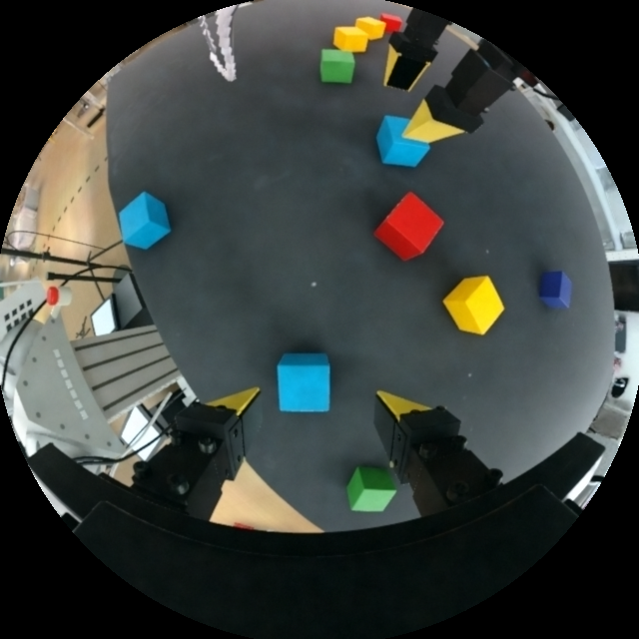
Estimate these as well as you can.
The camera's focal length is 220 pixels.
The blue cube at (309, 388) is at a depth of 13 centimeters.
The red cube at (414, 234) is at a depth of 12 centimeters.
The blue-violet cube at (553, 292) is at a depth of 14 centimeters.
Point (511, 448) is at a depth of 18 centimeters.
